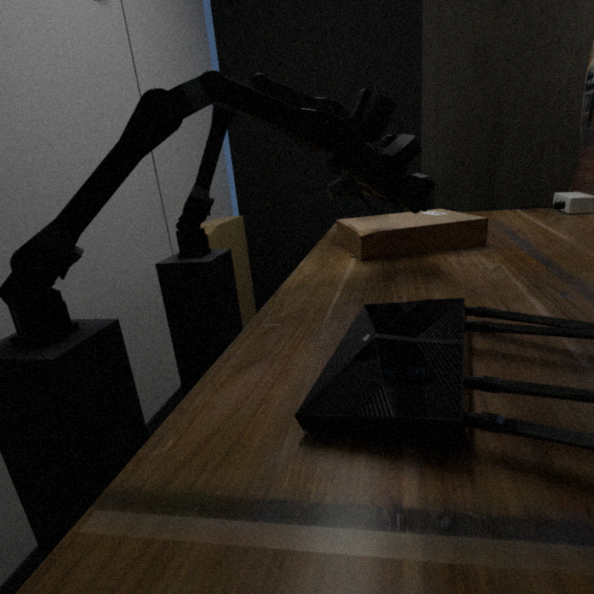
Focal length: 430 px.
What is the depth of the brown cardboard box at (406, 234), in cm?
95.1
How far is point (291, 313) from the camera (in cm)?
62.9
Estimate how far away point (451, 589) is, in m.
0.22
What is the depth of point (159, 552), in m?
0.26
